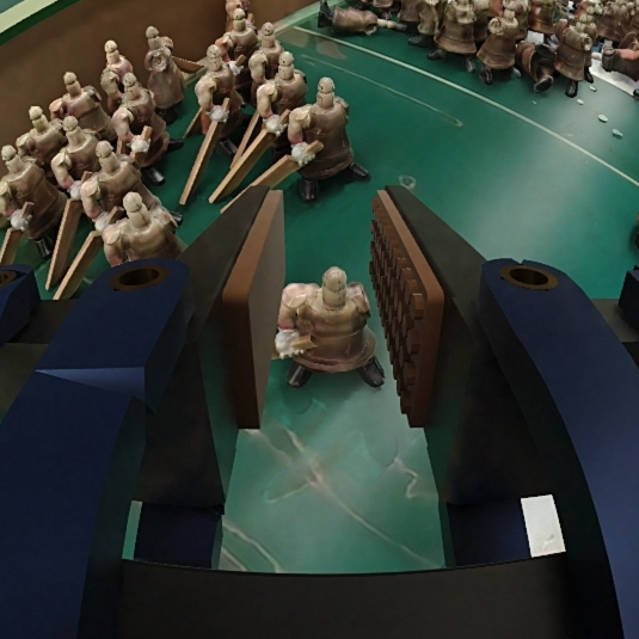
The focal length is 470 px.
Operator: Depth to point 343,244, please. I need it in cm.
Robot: Its depth is about 21.1 cm.
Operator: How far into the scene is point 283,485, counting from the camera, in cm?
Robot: The depth is 15.8 cm.
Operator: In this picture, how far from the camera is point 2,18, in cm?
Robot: About 18.6 cm.
